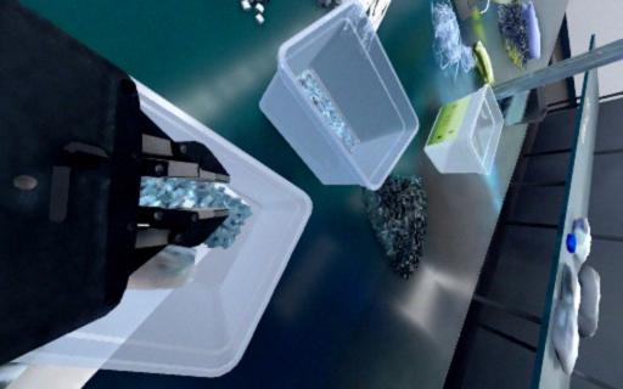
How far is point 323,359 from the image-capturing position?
1.191 ft

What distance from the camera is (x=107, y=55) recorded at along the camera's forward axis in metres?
0.214

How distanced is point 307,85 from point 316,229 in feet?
0.845

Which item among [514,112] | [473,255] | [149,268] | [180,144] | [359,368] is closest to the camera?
[180,144]

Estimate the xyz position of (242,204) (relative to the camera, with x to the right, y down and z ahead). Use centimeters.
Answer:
(-10.2, 1.5, 28.2)

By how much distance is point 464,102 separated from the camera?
0.517 metres

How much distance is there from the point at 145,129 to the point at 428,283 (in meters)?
0.690

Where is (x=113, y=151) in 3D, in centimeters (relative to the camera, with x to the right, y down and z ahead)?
(-6.4, -1.4, 6.1)

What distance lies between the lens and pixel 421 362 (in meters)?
0.533

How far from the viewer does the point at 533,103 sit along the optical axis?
0.782 meters

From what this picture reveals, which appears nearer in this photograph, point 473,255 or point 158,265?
point 158,265

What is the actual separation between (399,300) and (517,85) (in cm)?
82.6

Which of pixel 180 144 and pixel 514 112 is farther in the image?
pixel 514 112

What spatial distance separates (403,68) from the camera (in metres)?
0.494

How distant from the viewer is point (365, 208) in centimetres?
42.2

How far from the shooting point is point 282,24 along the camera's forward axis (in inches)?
12.70

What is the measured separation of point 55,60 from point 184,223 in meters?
0.080
